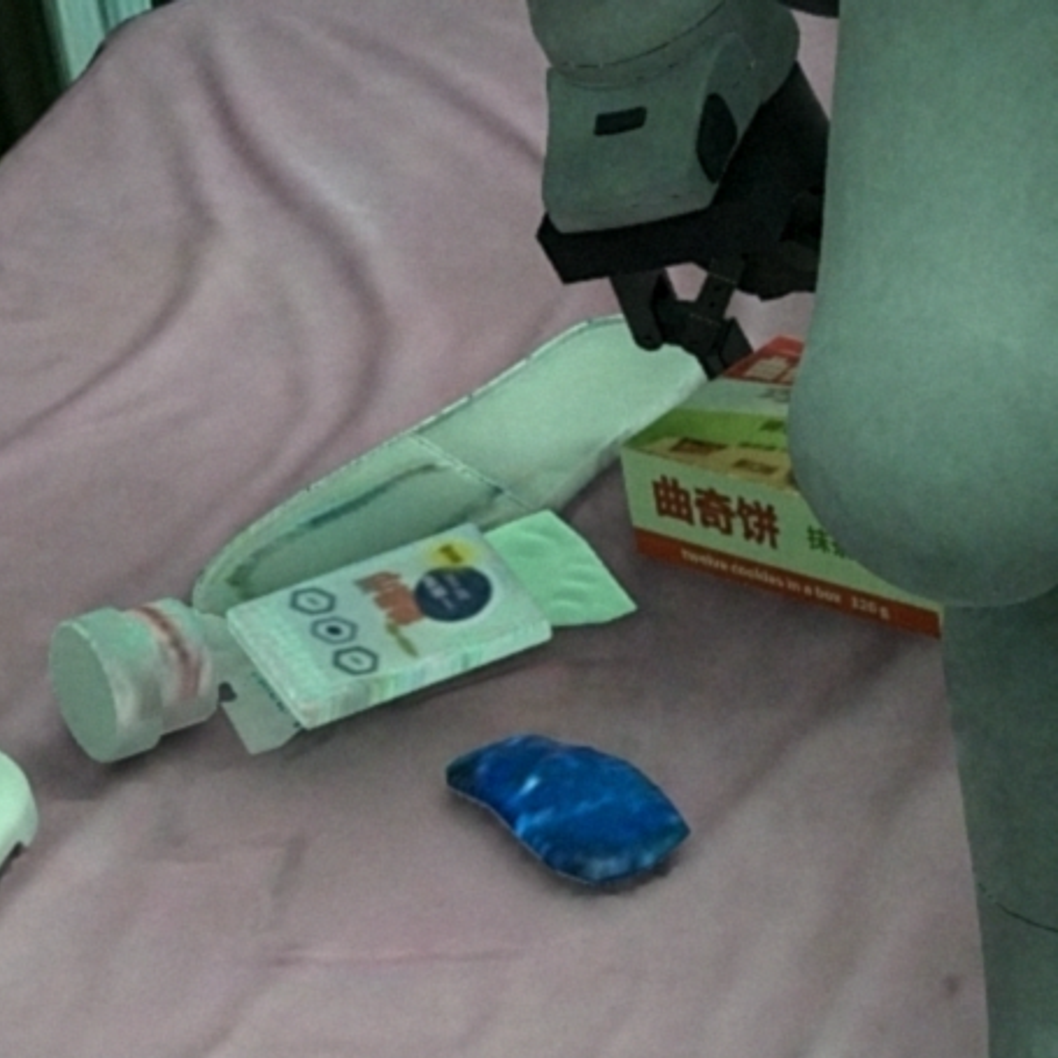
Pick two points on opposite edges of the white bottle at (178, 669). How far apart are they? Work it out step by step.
True size ≈ 4.8 cm
Edge pixels: (157, 602), (196, 722)
Apparent size = √((196 − 157)² + (722 − 602)²) = 126 px
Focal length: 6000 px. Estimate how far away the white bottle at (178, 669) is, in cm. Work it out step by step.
Depth = focal length × true size / apparent size = 6000 × 4.8 / 126 = 228.6 cm
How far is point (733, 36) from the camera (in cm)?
220.3
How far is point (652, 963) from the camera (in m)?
2.076
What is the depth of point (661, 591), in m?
2.295
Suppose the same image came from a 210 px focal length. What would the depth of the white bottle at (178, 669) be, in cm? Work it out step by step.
Depth = focal length × true size / apparent size = 210 × 4.8 / 126 = 8.0 cm
